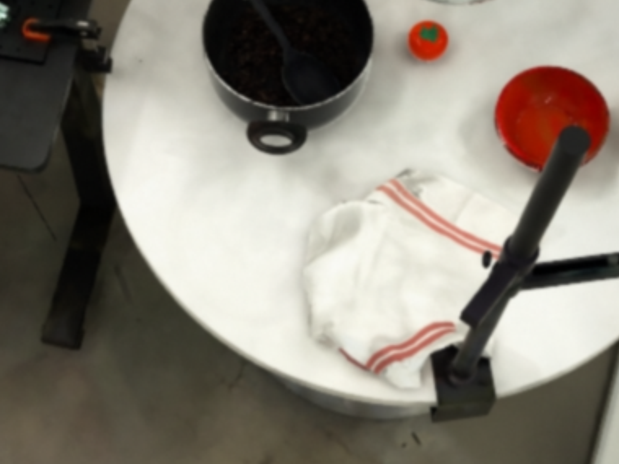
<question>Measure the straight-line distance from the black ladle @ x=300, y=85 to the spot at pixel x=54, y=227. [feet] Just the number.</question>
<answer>2.9</answer>
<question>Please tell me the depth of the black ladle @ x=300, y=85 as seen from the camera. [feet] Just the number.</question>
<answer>6.2</answer>
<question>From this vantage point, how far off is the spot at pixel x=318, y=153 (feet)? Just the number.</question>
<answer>6.1</answer>
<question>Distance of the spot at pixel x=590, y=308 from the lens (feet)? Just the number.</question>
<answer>5.8</answer>
